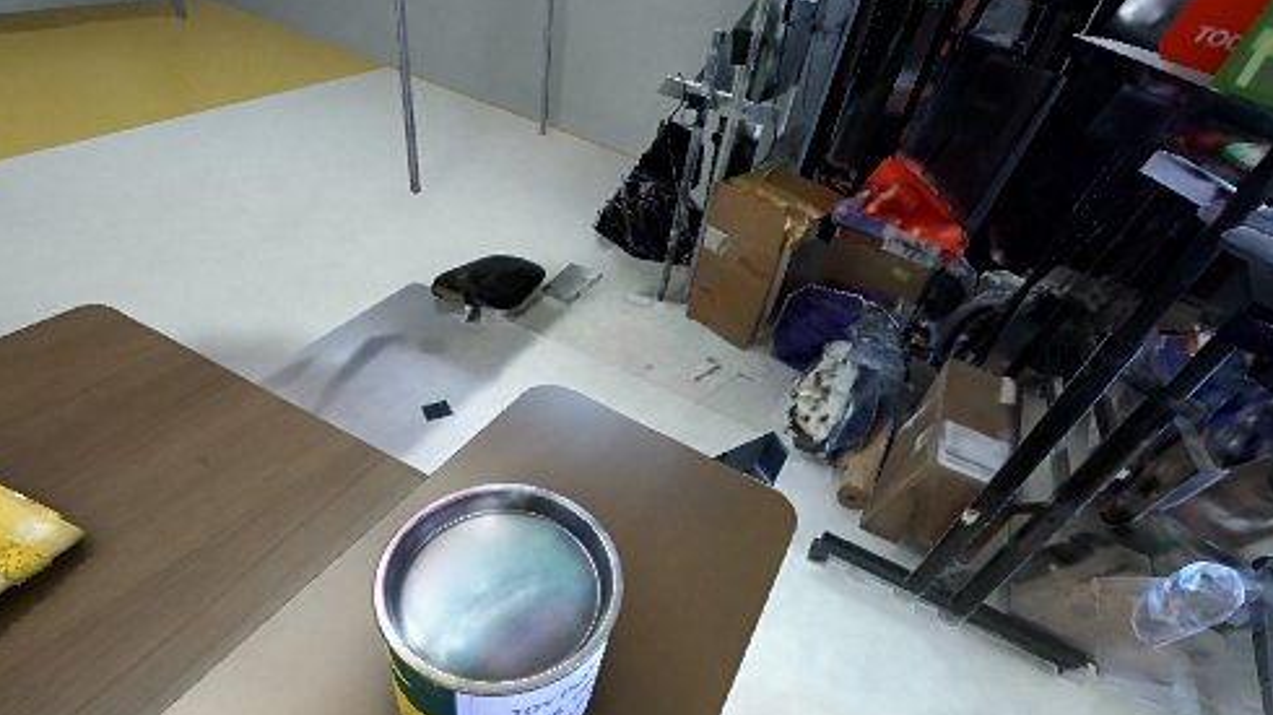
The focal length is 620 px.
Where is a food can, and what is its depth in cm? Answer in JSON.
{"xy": [489, 560], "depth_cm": 18.3}
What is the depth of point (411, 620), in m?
0.165
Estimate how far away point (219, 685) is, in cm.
18.9
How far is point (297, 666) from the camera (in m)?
0.197
